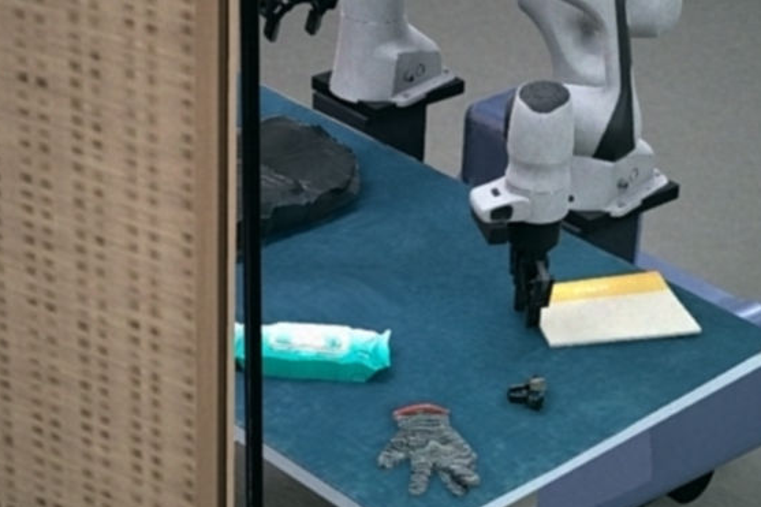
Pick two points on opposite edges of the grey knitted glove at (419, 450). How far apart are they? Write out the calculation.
Actual span ≈ 11.2 cm
Edge pixels: (382, 452), (471, 449)
Span in pixels = √((471 − 382)² + (452 − 449)²) = 89 px
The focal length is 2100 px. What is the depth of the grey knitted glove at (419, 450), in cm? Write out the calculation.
Depth = focal length × actual span ÷ span in pixels = 2100 × 11.2 ÷ 89 = 264.3 cm
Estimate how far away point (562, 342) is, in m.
2.884
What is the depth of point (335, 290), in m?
2.995
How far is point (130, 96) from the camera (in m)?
1.896
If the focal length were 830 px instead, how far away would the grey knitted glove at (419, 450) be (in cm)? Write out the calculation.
Depth = focal length × actual span ÷ span in pixels = 830 × 11.2 ÷ 89 = 104.4 cm
